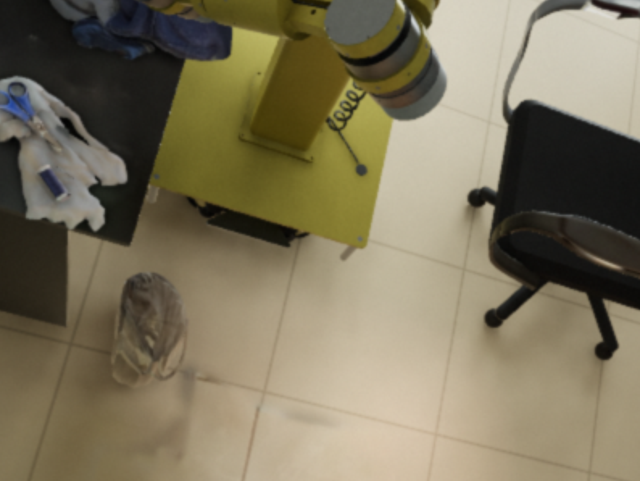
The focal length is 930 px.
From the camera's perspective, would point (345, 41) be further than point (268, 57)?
No

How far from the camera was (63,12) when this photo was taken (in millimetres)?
1606

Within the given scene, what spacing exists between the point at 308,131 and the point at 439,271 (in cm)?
62.3

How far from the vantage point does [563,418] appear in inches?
95.73

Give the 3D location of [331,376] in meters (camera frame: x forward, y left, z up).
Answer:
(2.310, -0.028, -0.340)

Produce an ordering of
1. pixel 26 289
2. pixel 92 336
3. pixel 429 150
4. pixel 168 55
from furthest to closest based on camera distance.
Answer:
pixel 429 150
pixel 92 336
pixel 26 289
pixel 168 55

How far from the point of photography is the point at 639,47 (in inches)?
114.43

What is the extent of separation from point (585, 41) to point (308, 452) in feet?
5.07

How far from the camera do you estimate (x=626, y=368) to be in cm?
253.0

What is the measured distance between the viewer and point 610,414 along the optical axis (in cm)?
247.2

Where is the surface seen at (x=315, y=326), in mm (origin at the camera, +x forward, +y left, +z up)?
(2342, 11, -217)

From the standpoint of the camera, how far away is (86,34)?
62.96 inches

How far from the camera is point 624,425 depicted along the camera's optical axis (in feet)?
8.11

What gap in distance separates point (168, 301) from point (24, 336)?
1.337 ft

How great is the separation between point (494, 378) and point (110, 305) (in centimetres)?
98.6

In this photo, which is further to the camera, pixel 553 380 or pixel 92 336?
pixel 553 380

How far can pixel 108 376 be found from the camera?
2182mm
